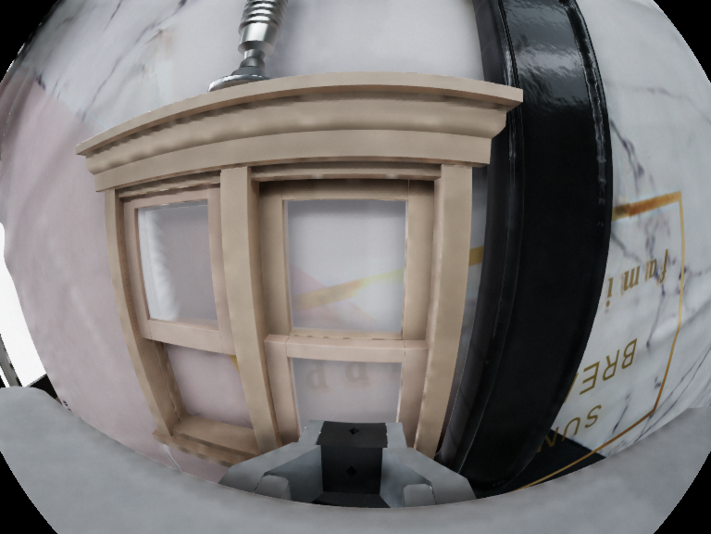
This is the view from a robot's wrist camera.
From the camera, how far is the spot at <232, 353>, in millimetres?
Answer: It's about 89 mm away.
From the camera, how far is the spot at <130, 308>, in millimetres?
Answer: It's about 87 mm away.
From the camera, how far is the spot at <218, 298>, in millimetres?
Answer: It's about 85 mm away.
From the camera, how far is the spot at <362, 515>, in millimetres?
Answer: It's about 28 mm away.
